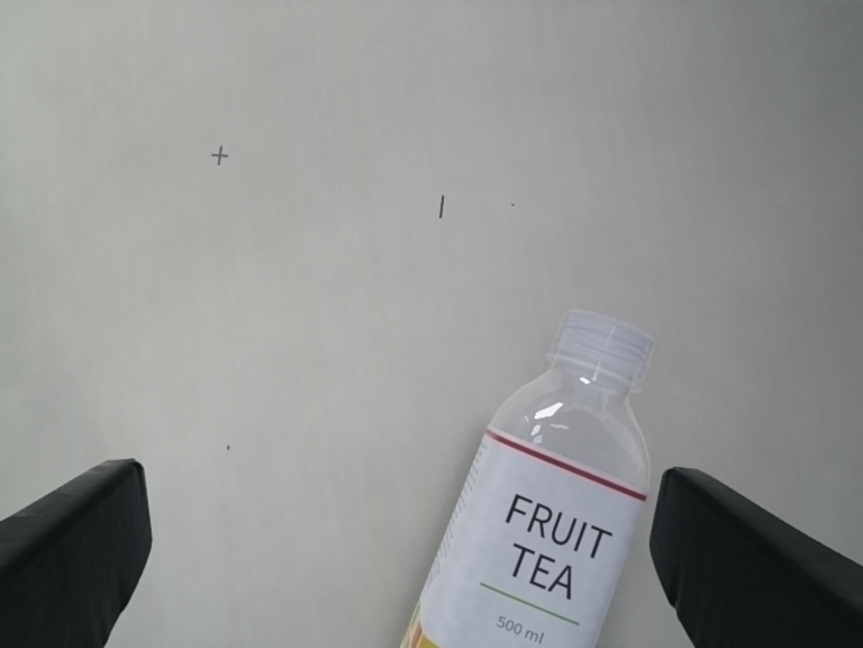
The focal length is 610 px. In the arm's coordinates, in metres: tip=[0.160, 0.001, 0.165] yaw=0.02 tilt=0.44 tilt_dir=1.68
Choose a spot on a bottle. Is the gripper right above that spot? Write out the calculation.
Bottle: at (562, 486)
Where the gripper would land: (416, 436)
Offset right in the image ≈ 0.053 m
Offset up in the image ≈ -0.011 m
Image right, in the arm's axes = (cos(yaw), sin(yaw)) = (cos(0.02), sin(0.02)) = (1.000, 0.020)
Image up, in the arm's axes = (-sin(yaw), cos(yaw)) = (-0.020, 1.000)
Move = offset right × image right + offset up × image up = 0.053 × (1.000, 0.020) + (-0.011) × (-0.020, 1.000) = (0.053, -0.010) m
Target = tip + move = (0.160, 0.001) + (0.053, -0.010) = (0.213, -0.009) m
Distance to move = √(0.053² + (-0.010)²) = 0.054 m
Lined up (within 0.02 m)? 0.054 ≥ 0.02, so no
